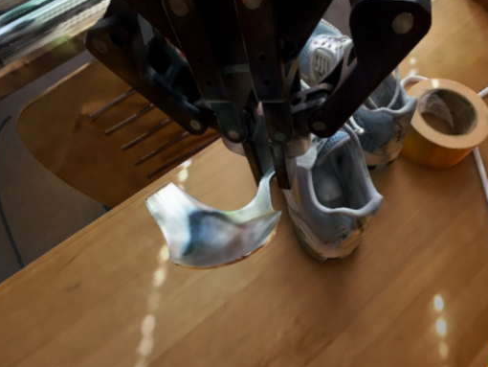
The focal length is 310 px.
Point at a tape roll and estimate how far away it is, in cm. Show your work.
Location: (462, 118)
Edge pixels: (442, 167), (452, 80)
Size in pixels = sqrt((452 - 442)^2 + (167 - 80)^2) = 88 px
Real size ≈ 12.3 cm
Depth = focal length * real size / size in pixels = 310 * 12.3 / 88 = 43.3 cm
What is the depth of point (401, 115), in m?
0.346
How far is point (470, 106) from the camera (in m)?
0.424
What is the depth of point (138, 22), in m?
0.121
